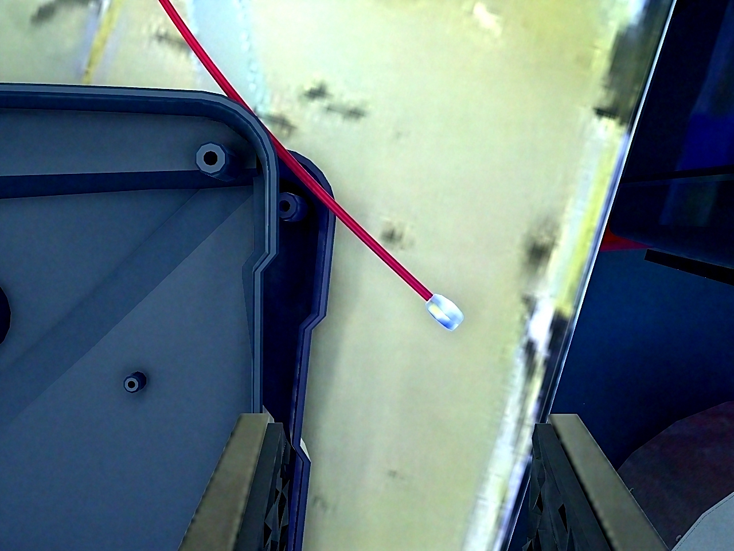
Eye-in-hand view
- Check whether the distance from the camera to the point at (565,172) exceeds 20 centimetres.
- yes
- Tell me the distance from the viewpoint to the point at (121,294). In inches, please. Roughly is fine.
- approx. 8 inches
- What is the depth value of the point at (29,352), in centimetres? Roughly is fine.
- approx. 21 centimetres
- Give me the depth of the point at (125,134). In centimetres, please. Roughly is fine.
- approx. 20 centimetres
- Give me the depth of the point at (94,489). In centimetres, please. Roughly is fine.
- approx. 21 centimetres
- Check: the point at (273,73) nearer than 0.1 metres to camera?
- no
